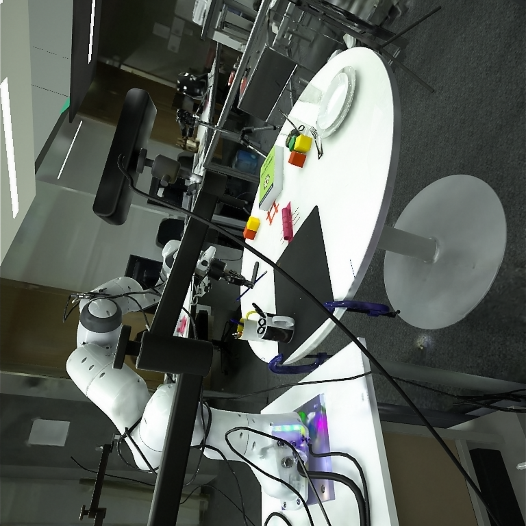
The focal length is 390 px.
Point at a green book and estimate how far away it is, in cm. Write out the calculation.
Pixel: (273, 166)
Edges: (270, 206), (273, 145)
Span in pixels = √((273 − 270)² + (206 − 145)²) = 61 px
Real span ≈ 29.0 cm
Depth = focal length × real span ÷ span in pixels = 390 × 29.0 ÷ 61 = 185.4 cm
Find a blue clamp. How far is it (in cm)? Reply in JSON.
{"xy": [379, 307], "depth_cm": 105.3}
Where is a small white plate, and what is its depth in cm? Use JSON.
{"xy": [335, 98], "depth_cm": 136.8}
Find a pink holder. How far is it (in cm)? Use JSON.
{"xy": [287, 217], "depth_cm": 154.9}
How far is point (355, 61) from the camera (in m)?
1.317
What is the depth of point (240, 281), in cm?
143.3
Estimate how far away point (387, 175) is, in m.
0.991
